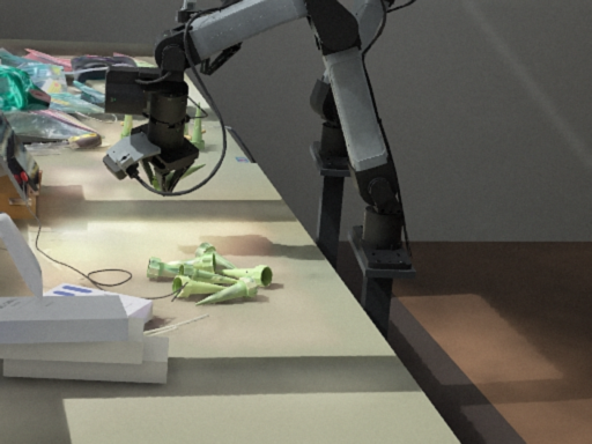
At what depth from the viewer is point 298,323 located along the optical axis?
6.659ft

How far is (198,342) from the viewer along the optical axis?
1.93 m

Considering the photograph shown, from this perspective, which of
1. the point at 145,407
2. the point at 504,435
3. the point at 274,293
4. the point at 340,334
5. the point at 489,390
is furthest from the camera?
the point at 489,390

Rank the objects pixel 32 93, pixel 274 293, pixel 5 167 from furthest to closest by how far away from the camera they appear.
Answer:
pixel 32 93
pixel 5 167
pixel 274 293

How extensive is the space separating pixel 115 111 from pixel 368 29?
2.650 ft

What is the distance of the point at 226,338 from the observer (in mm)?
1951

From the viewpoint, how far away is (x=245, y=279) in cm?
209.9

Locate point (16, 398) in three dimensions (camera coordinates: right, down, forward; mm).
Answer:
(-331, 209, 1709)

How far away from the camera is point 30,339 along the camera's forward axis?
1721 mm

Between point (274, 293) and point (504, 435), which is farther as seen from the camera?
point (504, 435)

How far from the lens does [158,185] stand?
7.571 feet

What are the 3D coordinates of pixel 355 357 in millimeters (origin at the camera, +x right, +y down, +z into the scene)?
(79, 181, 1918)

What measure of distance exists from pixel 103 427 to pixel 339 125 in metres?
1.33

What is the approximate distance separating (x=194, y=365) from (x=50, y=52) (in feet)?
7.37

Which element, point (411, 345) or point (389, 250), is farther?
point (411, 345)

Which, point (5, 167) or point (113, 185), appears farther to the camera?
point (113, 185)

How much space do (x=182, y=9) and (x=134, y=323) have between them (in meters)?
1.07

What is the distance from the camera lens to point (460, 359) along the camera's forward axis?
4.00 m

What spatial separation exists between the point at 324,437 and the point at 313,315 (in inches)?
16.34

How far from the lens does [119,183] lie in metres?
2.68

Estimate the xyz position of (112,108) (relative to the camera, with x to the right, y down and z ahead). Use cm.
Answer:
(-27.9, -17.3, 219.1)

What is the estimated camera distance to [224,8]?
7.207 feet

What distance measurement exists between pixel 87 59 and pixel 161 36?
1.19m
